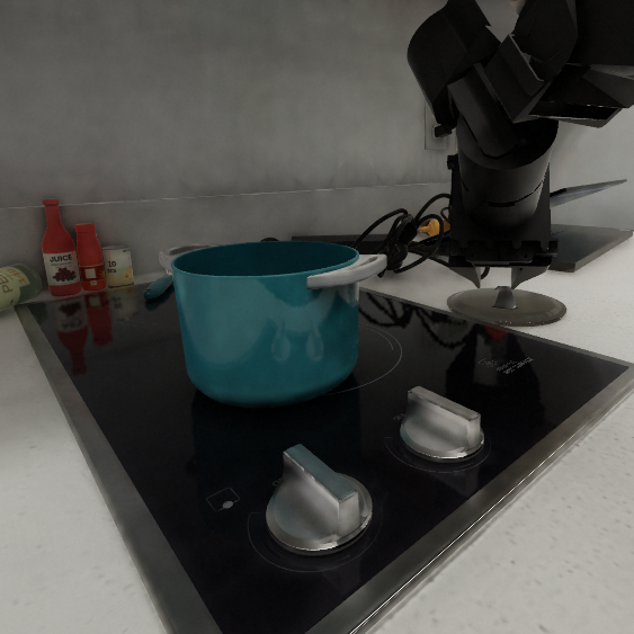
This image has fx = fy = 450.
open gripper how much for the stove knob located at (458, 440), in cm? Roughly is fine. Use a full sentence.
The stove knob located at (458, 440) has a width of 4cm.
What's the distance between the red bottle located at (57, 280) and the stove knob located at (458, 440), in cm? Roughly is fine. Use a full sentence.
Taking depth into account, the red bottle located at (57, 280) and the stove knob located at (458, 440) are 49cm apart.
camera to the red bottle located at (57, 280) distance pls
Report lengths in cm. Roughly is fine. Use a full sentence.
The distance between the lens and the red bottle located at (57, 280) is 51cm.
